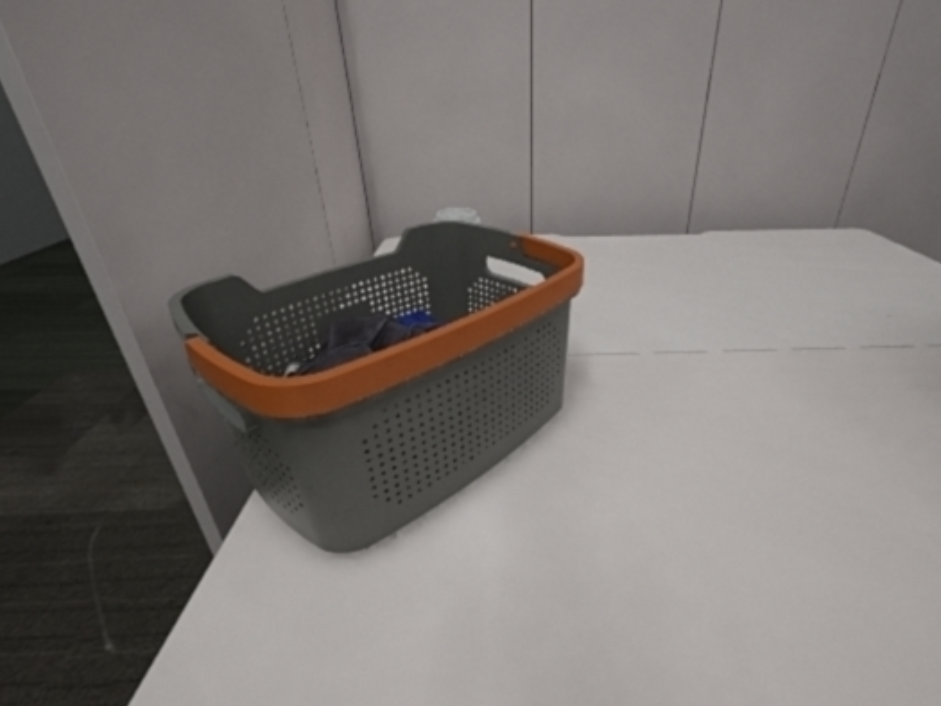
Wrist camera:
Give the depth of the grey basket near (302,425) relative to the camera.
~36.7 centimetres.
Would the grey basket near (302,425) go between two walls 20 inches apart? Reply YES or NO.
YES.
